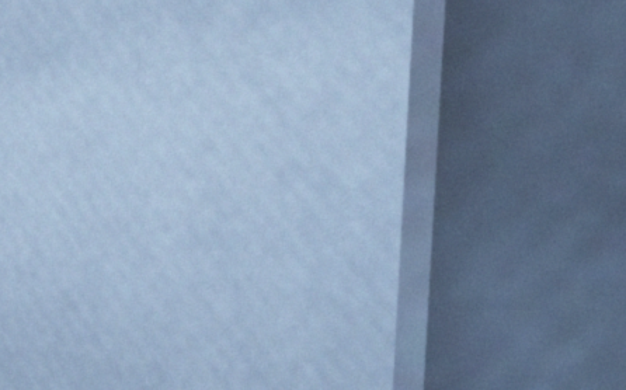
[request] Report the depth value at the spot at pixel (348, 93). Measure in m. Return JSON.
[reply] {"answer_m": 0.19}
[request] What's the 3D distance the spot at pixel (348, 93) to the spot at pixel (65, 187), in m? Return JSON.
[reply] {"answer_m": 0.06}
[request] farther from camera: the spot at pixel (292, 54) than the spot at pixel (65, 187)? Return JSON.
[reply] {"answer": false}
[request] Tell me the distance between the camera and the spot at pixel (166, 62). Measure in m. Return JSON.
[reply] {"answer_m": 0.21}
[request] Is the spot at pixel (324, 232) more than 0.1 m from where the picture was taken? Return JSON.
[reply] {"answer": true}
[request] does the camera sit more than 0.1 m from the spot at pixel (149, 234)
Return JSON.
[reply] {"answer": true}
